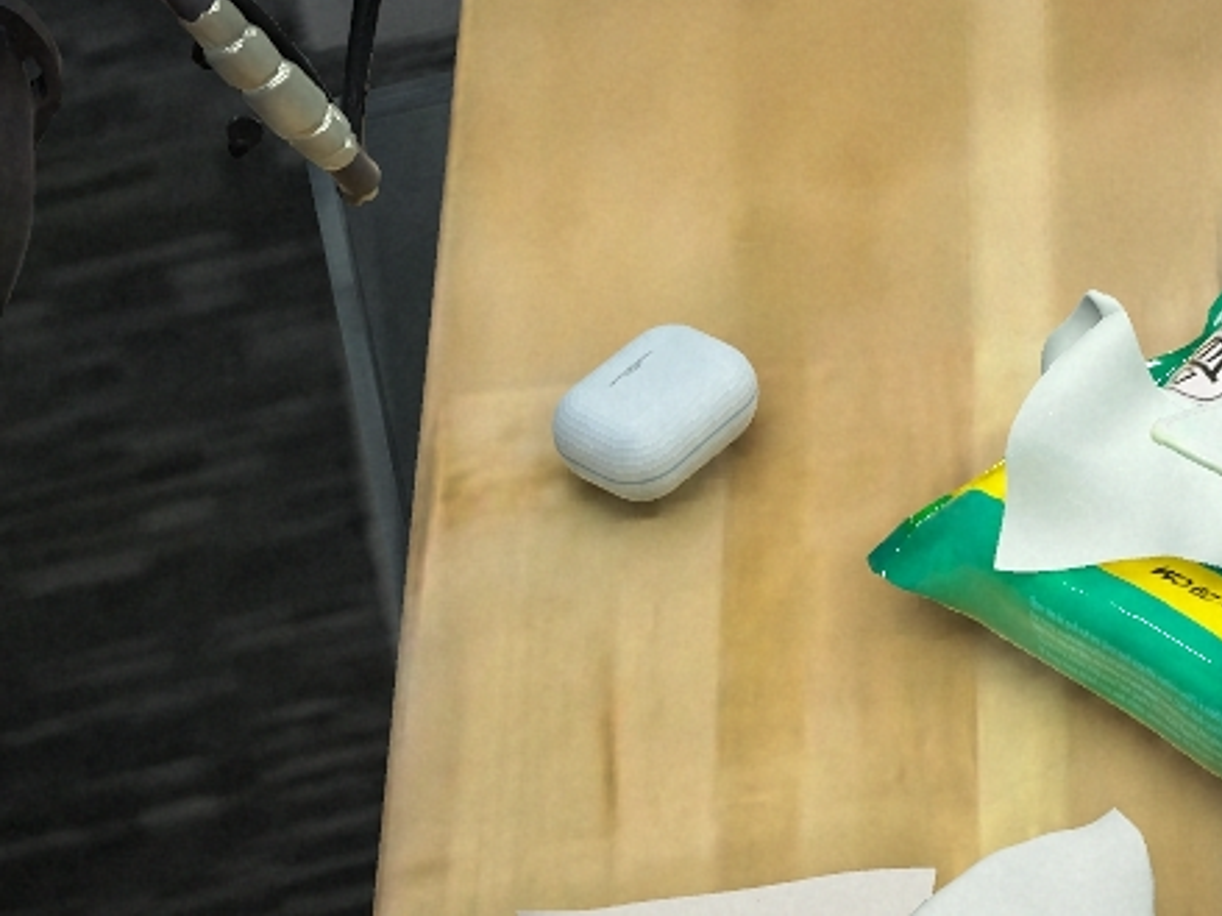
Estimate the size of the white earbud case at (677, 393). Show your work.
Real size ≈ 6.3 cm
Endpoints: (579, 474), (733, 348)
Size in pixels = √((733 - 579)² + (474 - 348)²) = 199 px
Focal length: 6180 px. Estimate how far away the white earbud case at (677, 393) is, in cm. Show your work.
Distance = focal length · real size / size in pixels = 6180 · 6.3 / 199 = 195.6 cm
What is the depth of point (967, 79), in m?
2.076
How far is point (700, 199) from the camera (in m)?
2.046
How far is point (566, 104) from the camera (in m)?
2.094
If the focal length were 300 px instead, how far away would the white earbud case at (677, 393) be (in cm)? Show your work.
Distance = focal length · real size / size in pixels = 300 · 6.3 / 199 = 9.5 cm
